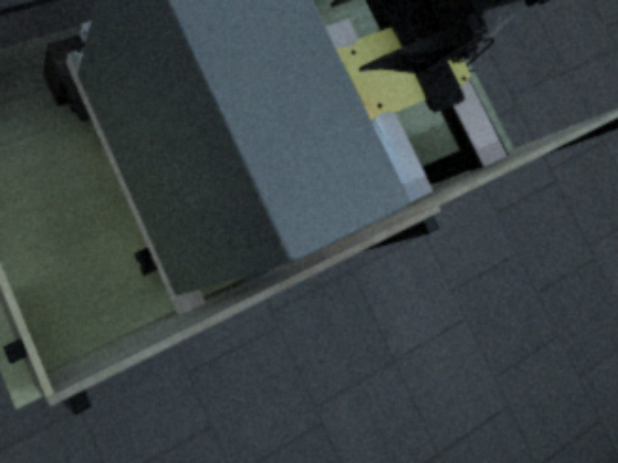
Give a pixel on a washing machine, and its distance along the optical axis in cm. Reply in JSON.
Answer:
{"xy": [220, 167], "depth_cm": 64.6}

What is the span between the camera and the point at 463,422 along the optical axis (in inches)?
87.87

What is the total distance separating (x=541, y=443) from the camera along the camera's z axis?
234.1 cm

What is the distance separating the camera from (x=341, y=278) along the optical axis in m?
2.132

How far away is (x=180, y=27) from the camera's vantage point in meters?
0.585

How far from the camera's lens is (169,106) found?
0.696 metres

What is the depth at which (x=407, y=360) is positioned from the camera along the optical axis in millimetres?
2184

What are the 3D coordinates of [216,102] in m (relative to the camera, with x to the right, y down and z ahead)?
(-0.085, -0.117, 0.588)

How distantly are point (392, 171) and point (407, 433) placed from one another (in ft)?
5.393

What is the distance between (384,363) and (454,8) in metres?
1.599

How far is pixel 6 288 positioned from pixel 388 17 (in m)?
0.792

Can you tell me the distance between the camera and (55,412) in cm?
171.3

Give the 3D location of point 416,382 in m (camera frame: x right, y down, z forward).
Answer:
(0.322, 0.463, 2.184)

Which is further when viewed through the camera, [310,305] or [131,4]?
[310,305]

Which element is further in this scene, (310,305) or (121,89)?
(310,305)

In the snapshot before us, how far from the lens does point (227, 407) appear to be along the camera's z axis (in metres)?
1.914

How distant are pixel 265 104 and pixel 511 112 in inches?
82.90
